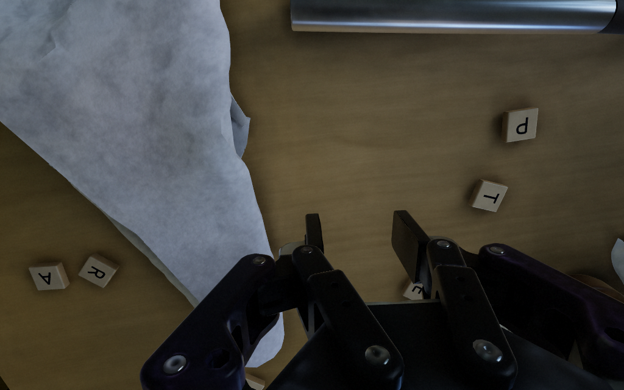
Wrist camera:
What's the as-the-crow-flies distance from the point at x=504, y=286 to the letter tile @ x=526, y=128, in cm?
12.6 cm.
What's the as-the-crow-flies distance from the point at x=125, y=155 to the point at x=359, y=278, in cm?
17.6 cm.
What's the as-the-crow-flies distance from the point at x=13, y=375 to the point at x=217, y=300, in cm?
29.2 cm.
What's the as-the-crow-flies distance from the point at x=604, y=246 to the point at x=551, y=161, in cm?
9.1 cm.
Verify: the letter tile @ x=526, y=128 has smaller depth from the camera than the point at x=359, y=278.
Yes.
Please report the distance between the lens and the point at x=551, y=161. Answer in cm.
21.7 cm.
